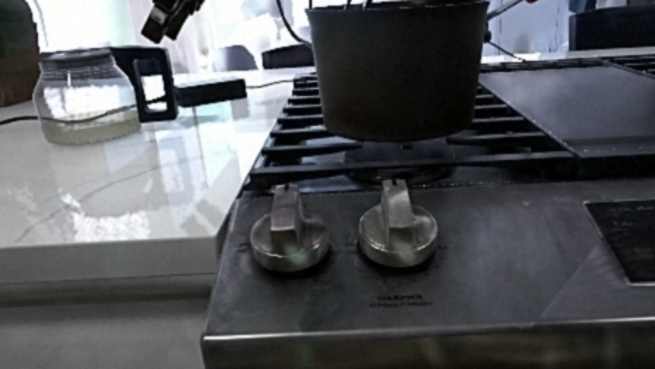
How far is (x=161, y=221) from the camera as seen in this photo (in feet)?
1.327

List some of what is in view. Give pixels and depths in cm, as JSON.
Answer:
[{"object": "black stove cooktop", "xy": [555, 161], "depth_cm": 40.0}, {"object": "coffee carafe", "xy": [110, 110], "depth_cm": 65.2}, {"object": "range knob", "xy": [401, 233], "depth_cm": 30.6}, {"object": "griddle plate", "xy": [565, 95], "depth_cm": 62.4}]

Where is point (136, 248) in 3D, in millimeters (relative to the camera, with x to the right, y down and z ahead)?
(-136, 46, 376)

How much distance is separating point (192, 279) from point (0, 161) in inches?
12.89

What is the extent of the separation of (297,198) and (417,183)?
184 mm

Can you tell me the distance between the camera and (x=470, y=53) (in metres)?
0.452

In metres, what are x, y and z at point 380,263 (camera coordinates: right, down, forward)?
(0.034, 0.050, 0.324)

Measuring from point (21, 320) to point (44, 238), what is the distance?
0.084m

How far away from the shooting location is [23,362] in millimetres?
435

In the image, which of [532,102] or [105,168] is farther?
[532,102]

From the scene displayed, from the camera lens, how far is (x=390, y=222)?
30.6 centimetres

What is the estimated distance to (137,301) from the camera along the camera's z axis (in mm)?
411

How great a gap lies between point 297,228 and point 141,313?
0.178 meters

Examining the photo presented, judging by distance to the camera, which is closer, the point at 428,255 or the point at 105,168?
the point at 428,255

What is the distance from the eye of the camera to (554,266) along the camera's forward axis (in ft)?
1.048

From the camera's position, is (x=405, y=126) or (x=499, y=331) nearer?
(x=499, y=331)

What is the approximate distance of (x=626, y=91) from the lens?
62.4 centimetres

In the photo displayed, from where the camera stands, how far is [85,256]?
380 mm
